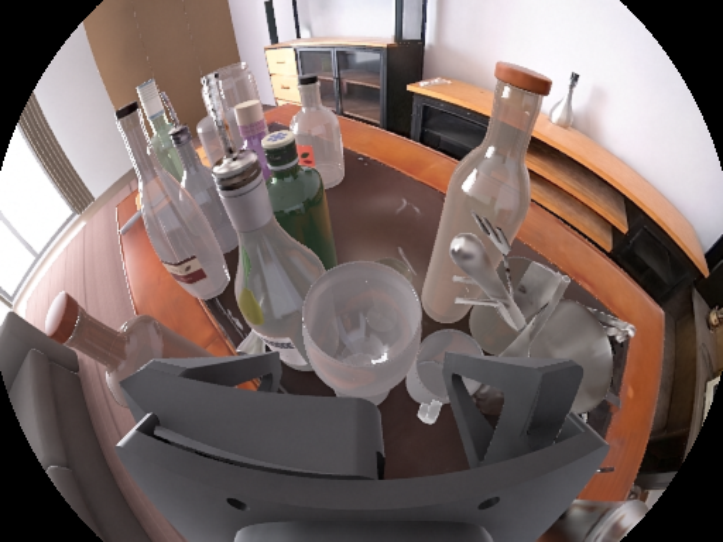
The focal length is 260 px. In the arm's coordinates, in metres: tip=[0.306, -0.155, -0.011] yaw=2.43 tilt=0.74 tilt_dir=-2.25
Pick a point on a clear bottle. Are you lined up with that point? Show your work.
Clear bottle: pixel (175, 247)
Spot straight below the gripper: (365, 385)
Gap right in the image ~ -0.228 m
Gap up in the image ~ 0.135 m
Image right, in the arm's axes = (cos(yaw), sin(yaw)) = (cos(2.43), sin(2.43)) = (-0.757, 0.653)
Image up, in the arm's axes = (-sin(yaw), cos(yaw)) = (-0.653, -0.757)
Move = gap right * image right + gap up * image up = -0.228 * (-0.757, 0.653) + 0.135 * (-0.653, -0.757) = (0.084, -0.251) m
New position = tip + move = (0.306, -0.155) + (0.084, -0.251) = (0.390, -0.406) m
Length of the move = sqrt(0.084**2 + (-0.251)**2) = 0.265 m
Lined up (within 0.02 m)? 0.265 >= 0.02, so no
